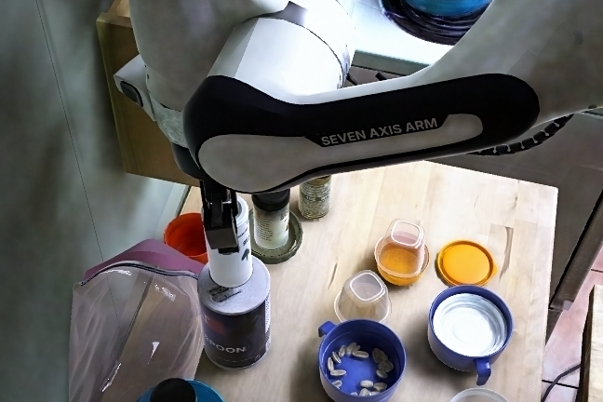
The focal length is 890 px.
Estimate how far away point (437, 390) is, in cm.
111.8
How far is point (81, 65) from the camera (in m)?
0.868
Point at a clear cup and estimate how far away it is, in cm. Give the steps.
Position in the image: (406, 244)
Endpoints: (375, 248), (427, 248)
Size in pixels = 427 − 375 = 52 px
Physical size ≈ 7.1 cm
Depth = focal length × physical size ÷ size in pixels = 890 × 7.1 ÷ 52 = 121.5 cm
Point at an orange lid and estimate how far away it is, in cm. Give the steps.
Position in the image: (481, 266)
Endpoints: (437, 263), (494, 263)
Size in pixels = 494 − 437 = 57 px
Physical size ≈ 7.9 cm
Depth = focal length × physical size ÷ size in pixels = 890 × 7.9 ÷ 57 = 123.4 cm
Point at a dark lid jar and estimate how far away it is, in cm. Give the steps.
Position in the image: (275, 231)
Endpoints: (254, 226), (288, 226)
Size in pixels = 288 − 254 = 34 px
Physical size ≈ 4.5 cm
Depth = focal length × physical size ÷ size in pixels = 890 × 4.5 ÷ 34 = 117.8 cm
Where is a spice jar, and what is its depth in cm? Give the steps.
Position in the image: (314, 193)
Endpoints: (298, 197), (330, 197)
Size in pixels = 330 − 298 = 32 px
Physical size ≈ 4.4 cm
Depth = focal length × physical size ÷ size in pixels = 890 × 4.4 ÷ 32 = 122.4 cm
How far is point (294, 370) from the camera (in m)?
1.121
